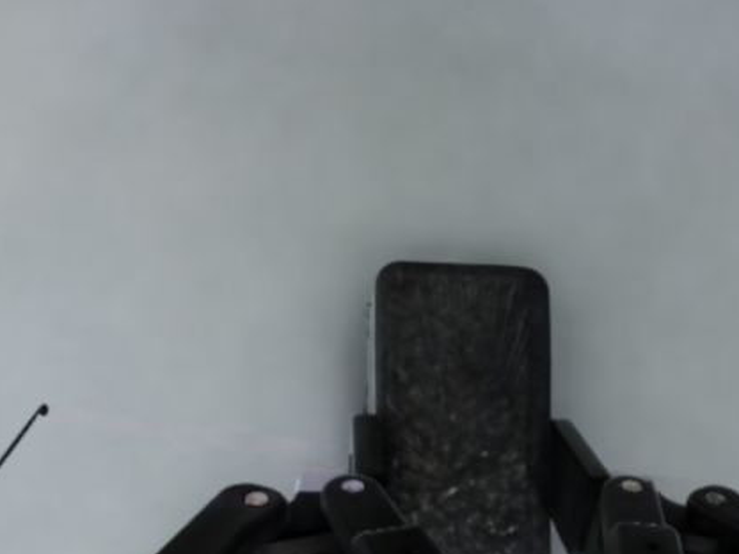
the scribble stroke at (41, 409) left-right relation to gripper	left
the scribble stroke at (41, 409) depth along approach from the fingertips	26 millimetres
